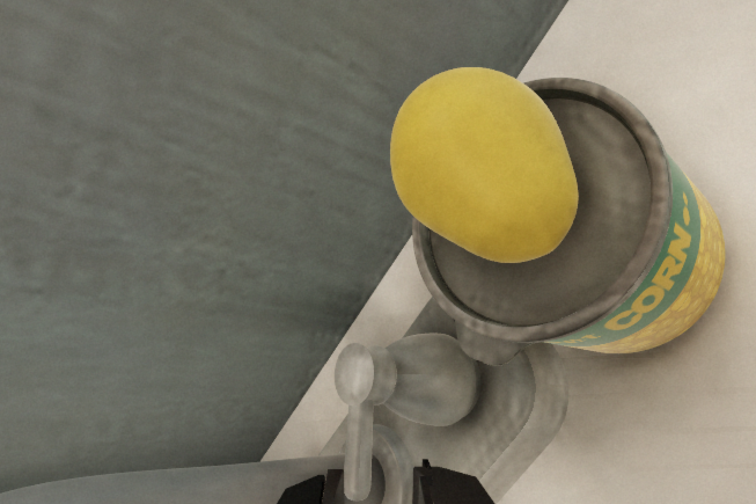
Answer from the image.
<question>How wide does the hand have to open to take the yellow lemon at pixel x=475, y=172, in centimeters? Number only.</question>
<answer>3.9</answer>
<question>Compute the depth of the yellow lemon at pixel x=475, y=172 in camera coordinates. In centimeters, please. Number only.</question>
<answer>8.0</answer>
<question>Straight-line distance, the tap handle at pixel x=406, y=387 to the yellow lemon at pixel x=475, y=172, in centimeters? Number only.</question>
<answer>7.9</answer>
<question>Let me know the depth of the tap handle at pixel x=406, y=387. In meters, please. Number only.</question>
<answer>0.132</answer>
